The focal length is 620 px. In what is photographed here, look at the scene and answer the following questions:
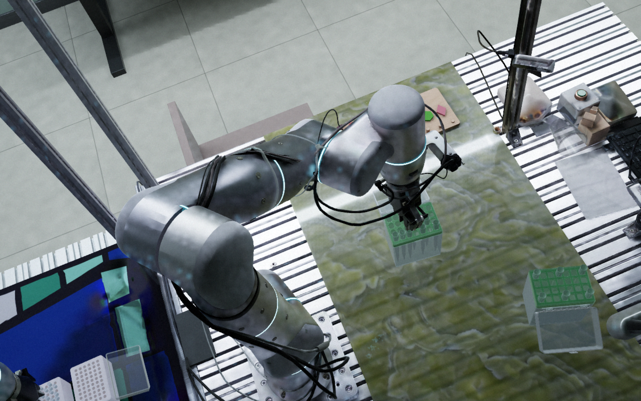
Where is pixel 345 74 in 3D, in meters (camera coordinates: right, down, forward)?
(0.117, -0.590, 2.919)

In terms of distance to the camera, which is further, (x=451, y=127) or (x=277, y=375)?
(x=451, y=127)

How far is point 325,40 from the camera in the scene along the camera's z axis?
3.049m

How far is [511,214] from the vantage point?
1600 mm

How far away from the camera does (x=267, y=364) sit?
3.452 ft

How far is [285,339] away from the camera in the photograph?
39.02 inches

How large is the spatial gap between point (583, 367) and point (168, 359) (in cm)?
102.2

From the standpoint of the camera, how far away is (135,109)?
3.002m

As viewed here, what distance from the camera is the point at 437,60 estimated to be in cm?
288.0

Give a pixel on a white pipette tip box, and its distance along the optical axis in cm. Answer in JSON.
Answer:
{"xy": [65, 385], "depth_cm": 160.1}

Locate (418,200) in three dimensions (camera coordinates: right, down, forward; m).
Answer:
(0.201, -0.001, 1.266)

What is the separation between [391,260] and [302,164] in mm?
679

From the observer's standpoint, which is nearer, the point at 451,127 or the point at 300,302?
the point at 300,302

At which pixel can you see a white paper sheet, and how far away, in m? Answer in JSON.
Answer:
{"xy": [587, 171], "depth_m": 1.629}

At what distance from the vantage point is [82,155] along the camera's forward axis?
2.904 m

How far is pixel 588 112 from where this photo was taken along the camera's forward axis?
66.08 inches

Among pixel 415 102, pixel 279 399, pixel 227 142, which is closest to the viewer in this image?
pixel 415 102

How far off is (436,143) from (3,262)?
219.5cm

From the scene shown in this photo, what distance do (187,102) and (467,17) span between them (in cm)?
141.1

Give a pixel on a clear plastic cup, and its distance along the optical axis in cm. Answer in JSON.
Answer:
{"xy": [568, 134], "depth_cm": 161.3}
